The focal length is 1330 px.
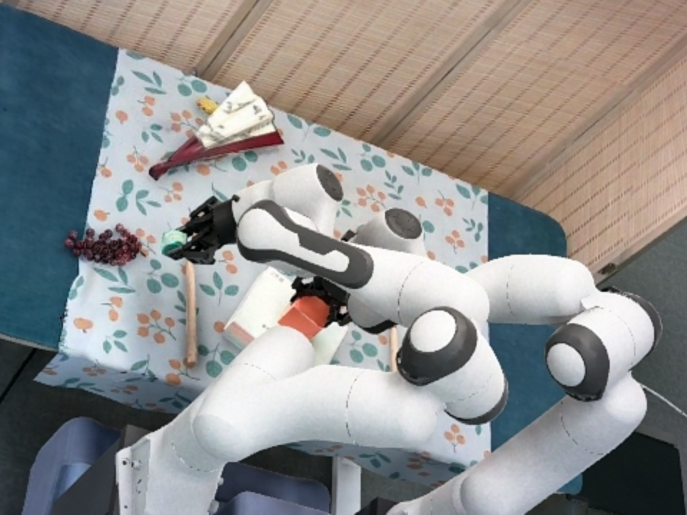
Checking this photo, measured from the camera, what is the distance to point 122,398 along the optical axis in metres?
2.461

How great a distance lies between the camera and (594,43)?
303.2 cm

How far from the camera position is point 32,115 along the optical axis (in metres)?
2.519

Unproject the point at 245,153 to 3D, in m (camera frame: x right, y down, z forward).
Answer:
(-0.202, -0.214, 2.750)

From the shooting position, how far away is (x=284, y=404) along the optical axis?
76.10 inches

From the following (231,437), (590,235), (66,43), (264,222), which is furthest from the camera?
(590,235)

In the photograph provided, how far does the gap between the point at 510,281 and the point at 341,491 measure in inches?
56.20

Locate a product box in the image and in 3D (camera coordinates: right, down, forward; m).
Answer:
[235,335], at (-0.201, 0.145, 2.482)

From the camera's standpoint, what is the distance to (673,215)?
9.376ft

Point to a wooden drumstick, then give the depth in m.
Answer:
(192, 336), 2.440 m

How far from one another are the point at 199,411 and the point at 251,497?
0.440 meters

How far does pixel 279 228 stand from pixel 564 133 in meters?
1.483

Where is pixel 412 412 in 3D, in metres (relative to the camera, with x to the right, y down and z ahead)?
(0.097, 0.216, 1.855)

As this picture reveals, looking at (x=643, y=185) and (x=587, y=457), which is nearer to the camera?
(x=587, y=457)

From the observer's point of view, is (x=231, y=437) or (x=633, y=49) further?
(x=633, y=49)

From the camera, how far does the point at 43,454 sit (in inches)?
109.34

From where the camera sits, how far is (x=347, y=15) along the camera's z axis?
2864 mm

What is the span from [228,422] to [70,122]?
2.881ft

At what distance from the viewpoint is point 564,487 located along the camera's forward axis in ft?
9.048
